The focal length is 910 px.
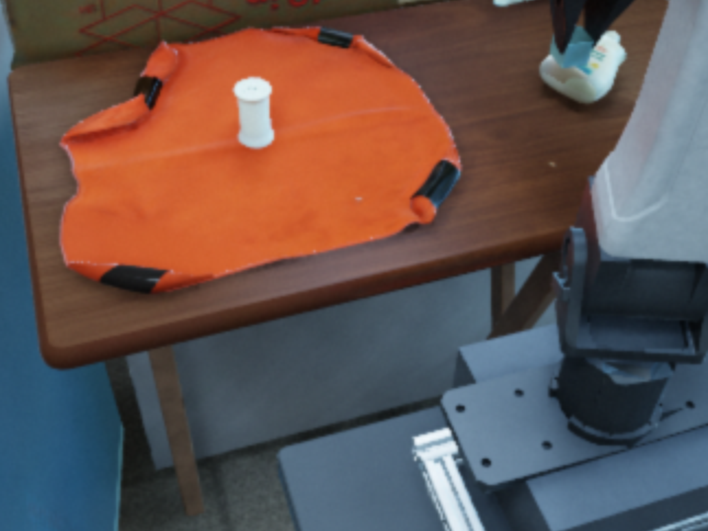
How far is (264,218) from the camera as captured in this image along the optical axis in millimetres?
679

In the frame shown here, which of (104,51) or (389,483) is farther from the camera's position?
(104,51)

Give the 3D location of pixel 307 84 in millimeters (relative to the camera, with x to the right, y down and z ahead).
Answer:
(-41, -159, 797)

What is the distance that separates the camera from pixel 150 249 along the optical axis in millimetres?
655

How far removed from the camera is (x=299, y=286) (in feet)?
2.089

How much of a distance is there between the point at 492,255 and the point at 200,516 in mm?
841

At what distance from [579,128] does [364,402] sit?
0.718 m

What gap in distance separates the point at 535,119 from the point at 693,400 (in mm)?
296

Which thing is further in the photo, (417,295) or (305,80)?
(417,295)

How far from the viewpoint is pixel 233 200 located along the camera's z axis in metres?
0.692

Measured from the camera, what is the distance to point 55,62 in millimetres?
818

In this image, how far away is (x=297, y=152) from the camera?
2.403ft

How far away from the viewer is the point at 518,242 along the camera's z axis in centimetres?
67.2

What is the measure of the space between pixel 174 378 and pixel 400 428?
531mm

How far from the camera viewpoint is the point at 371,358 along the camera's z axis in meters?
1.307

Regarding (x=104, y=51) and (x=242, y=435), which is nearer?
(x=104, y=51)

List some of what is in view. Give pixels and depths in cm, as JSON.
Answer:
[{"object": "orange cloth", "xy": [167, 231], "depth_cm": 66.7}, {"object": "white spool shaped shaker", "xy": [257, 102], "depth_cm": 70.3}, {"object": "blue cube", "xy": [575, 49], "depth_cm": 70.3}]

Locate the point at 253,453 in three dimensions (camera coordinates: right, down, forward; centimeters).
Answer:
(-15.7, 29.1, 141.9)
